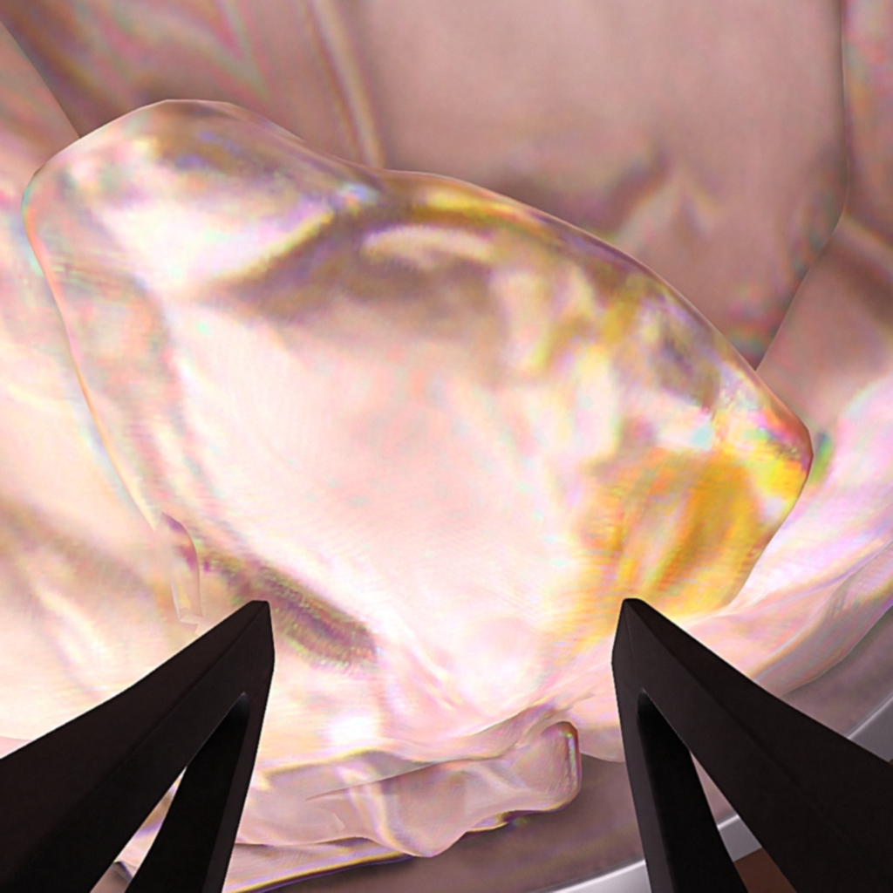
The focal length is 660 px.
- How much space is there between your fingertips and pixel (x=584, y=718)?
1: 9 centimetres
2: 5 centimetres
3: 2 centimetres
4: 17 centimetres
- 1
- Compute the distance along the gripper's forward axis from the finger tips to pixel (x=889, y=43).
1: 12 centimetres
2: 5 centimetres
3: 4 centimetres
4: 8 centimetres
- 3
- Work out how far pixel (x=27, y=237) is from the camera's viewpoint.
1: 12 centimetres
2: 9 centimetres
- 2
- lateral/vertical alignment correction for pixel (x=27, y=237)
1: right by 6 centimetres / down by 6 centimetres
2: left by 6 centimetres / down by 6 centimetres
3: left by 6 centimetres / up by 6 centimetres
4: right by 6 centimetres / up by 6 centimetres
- 3
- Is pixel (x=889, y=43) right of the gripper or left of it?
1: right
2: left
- 1
